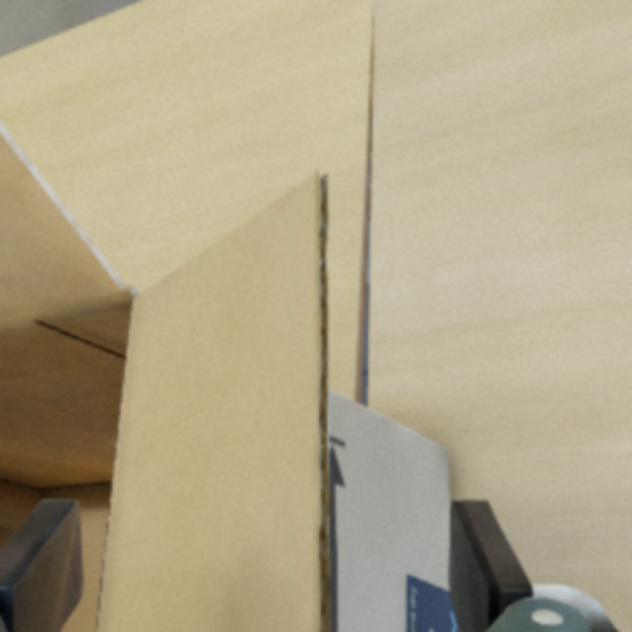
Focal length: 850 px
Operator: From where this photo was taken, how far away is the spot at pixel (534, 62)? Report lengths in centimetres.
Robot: 55.8 cm
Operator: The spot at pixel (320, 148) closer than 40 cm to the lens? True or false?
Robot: false
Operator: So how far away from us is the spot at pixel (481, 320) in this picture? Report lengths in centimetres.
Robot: 51.8 cm
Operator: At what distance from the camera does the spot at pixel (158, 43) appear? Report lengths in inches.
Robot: 30.9 in
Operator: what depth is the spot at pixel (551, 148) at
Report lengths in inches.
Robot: 20.9 in
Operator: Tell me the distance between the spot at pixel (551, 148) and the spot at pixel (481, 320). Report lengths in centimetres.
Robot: 11.9 cm
